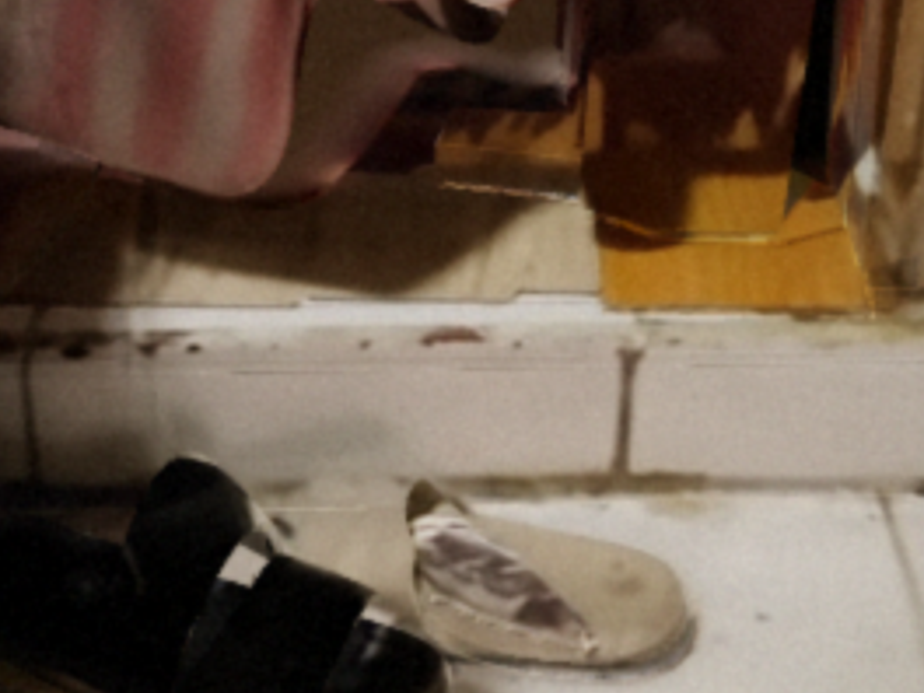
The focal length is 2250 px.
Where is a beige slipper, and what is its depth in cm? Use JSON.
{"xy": [589, 596], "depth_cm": 111.9}
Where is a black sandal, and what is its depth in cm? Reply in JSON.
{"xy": [260, 666], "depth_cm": 101.0}
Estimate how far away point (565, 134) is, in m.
1.250
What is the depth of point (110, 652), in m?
1.019
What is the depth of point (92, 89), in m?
1.104
